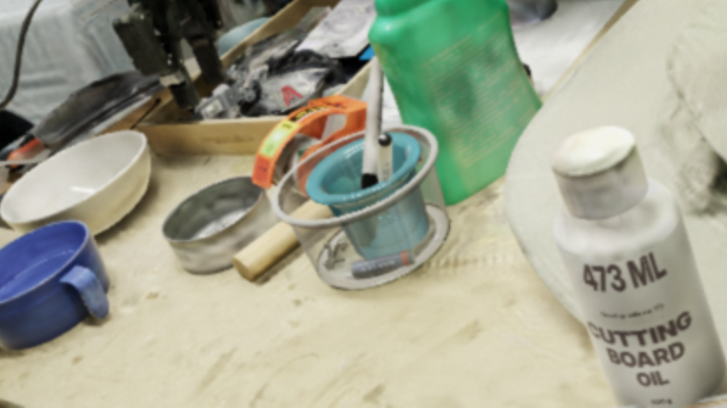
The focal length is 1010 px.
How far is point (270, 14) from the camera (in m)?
1.192
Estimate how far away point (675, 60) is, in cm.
54.2
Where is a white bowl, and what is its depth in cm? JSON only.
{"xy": [79, 172], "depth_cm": 97.9}
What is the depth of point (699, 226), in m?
0.525
